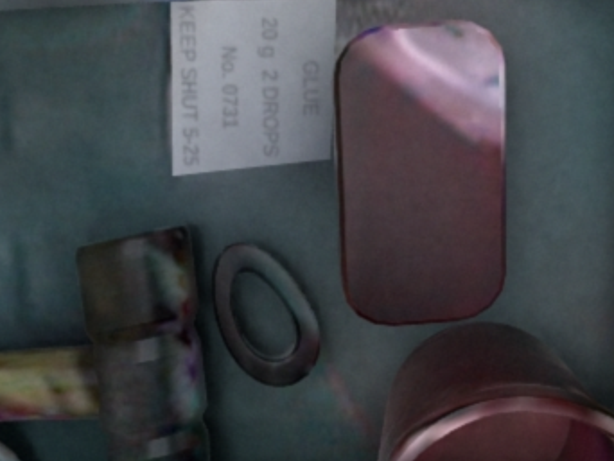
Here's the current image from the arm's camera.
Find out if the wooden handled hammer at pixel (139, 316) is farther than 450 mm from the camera nope
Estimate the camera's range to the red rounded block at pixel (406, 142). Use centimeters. 21.7 cm
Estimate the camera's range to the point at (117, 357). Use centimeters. 23.6 cm
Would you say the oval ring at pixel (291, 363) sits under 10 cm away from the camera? nope
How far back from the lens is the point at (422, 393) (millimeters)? 211 mm
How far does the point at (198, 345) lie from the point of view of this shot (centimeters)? 24.4 cm
